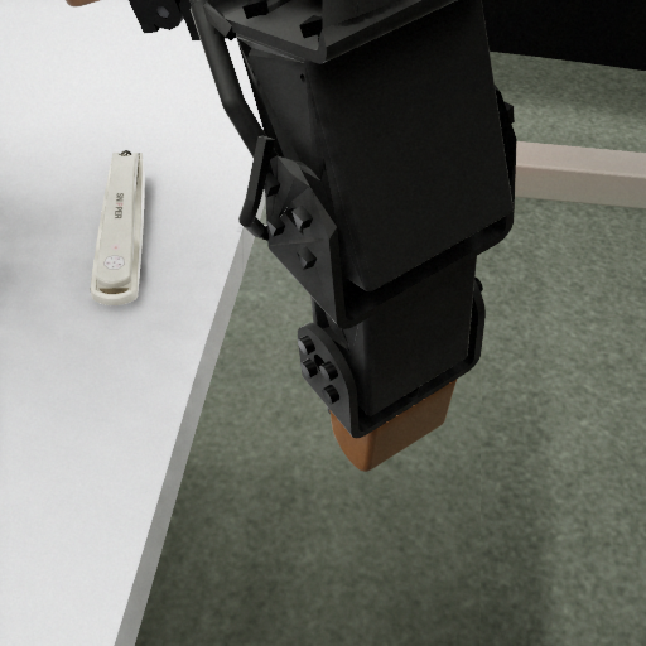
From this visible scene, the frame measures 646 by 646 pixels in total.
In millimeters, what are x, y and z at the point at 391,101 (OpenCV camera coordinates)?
(11, -35, 156)

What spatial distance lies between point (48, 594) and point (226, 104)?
0.467ft

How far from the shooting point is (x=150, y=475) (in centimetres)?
27.5

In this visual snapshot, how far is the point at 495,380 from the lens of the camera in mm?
1178

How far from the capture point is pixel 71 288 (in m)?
0.326

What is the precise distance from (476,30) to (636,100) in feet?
5.186

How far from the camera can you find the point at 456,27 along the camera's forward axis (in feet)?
0.515

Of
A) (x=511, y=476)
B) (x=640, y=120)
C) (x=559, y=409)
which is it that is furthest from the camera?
(x=640, y=120)

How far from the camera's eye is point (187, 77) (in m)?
0.418

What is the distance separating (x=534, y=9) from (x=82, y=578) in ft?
4.436

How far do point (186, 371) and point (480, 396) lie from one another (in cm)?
88.9

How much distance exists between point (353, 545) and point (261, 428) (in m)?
0.178

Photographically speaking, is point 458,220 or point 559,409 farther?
point 559,409

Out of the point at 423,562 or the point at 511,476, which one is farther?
the point at 511,476

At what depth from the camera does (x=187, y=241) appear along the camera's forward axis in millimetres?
344

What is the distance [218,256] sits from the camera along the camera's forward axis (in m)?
0.339

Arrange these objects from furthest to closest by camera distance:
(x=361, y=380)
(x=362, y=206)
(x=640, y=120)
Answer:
(x=640, y=120)
(x=361, y=380)
(x=362, y=206)

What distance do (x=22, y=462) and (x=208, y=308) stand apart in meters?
0.078

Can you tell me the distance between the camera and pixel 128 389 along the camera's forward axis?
0.296m

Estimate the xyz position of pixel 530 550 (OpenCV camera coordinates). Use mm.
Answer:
(212, 233, 1016)

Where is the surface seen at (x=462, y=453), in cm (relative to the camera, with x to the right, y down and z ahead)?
(15.4, 14.4, 109.9)

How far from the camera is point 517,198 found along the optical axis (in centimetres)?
142.7

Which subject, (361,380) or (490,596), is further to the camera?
(490,596)
